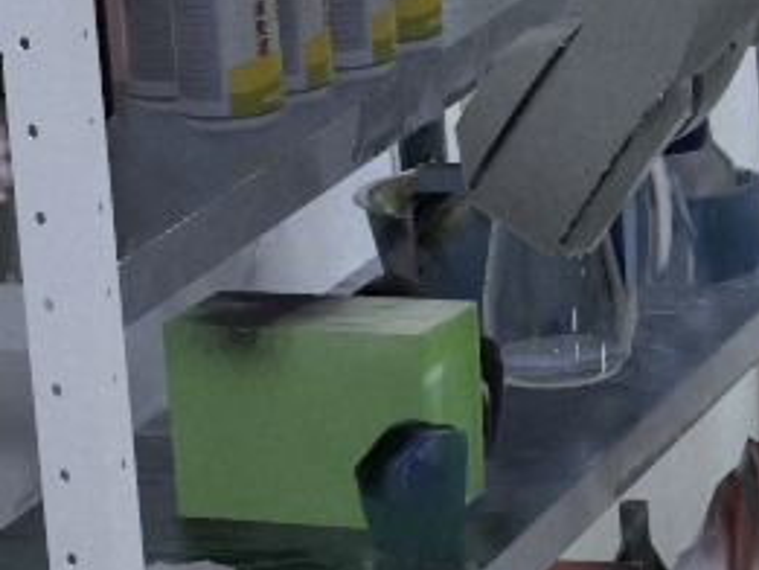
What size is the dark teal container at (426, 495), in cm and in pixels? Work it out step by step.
Actual size ≈ 9.5 cm
Edge pixels: (407, 557), (415, 419)
Apparent size = √((415 - 407)² + (557 - 419)²) = 138 px
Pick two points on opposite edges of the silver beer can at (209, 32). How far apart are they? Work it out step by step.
Actual size ≈ 6.6 cm
Edge pixels: (172, 35), (278, 27)
Apparent size = √((278 - 172)² + (35 - 27)²) = 106 px
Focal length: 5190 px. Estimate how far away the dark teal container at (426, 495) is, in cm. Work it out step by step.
Depth = focal length × actual size / apparent size = 5190 × 9.5 / 138 = 357.3 cm
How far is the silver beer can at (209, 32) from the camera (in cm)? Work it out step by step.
Depth = focal length × actual size / apparent size = 5190 × 6.6 / 106 = 323.2 cm
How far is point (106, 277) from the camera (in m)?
2.92
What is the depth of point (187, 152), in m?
3.20
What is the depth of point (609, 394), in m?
3.94
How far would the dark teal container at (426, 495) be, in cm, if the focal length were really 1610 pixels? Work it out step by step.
Depth = focal length × actual size / apparent size = 1610 × 9.5 / 138 = 110.8 cm
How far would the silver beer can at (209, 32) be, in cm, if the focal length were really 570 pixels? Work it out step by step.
Depth = focal length × actual size / apparent size = 570 × 6.6 / 106 = 35.5 cm
